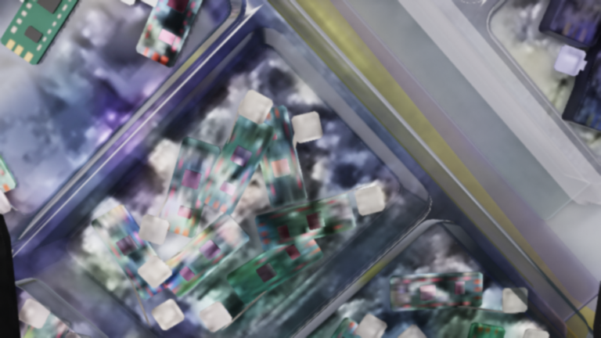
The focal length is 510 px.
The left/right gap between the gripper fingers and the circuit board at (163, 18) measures 4 centimeters to the left.
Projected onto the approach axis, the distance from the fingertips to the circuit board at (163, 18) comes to 7 centimeters.
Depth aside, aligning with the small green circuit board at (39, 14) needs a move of 7 centimeters to the left and 4 centimeters up.
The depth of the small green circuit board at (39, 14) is 14 centimeters.
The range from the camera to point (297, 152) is 15 centimeters.
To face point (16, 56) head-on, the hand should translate 8 centimeters to the left and 3 centimeters up.
